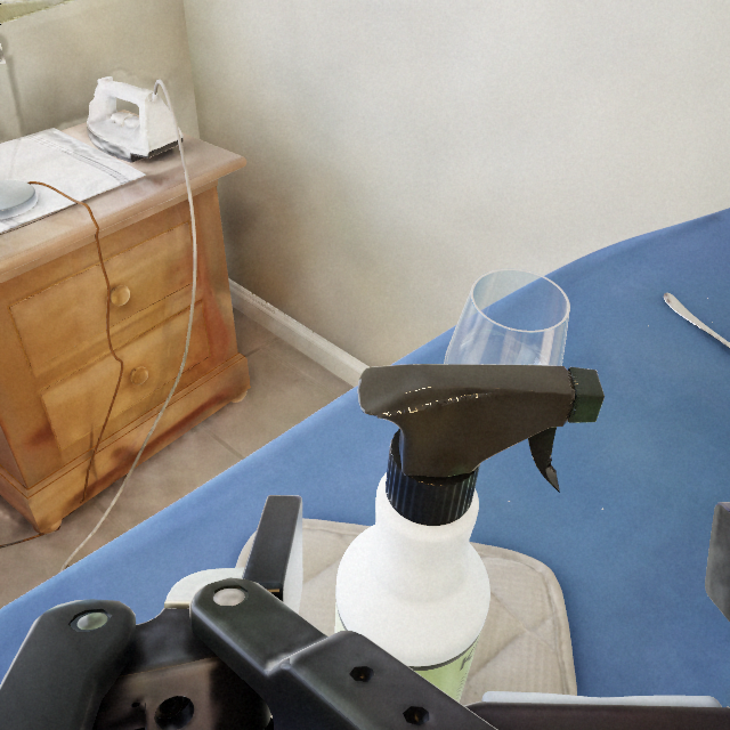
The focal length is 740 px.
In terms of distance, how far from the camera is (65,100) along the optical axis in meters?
1.632

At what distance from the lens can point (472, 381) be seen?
0.236m

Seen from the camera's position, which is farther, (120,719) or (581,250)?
(581,250)

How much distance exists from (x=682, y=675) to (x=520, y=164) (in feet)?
3.300

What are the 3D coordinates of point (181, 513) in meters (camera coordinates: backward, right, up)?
(-0.501, -0.125, -0.101)

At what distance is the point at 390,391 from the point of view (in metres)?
0.237

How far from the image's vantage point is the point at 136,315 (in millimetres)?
1499

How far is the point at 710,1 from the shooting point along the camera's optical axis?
96.3cm

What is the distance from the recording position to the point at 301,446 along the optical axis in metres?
0.549

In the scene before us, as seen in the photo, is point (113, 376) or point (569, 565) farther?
point (113, 376)

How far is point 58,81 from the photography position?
5.253 feet

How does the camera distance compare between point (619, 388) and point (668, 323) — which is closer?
point (619, 388)

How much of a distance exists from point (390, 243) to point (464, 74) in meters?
0.425

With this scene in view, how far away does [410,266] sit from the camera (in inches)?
62.95

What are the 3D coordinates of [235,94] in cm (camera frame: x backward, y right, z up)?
(-175.0, -30.8, 64.5)

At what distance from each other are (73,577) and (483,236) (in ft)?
3.631

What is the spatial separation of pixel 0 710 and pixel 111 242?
1389 mm
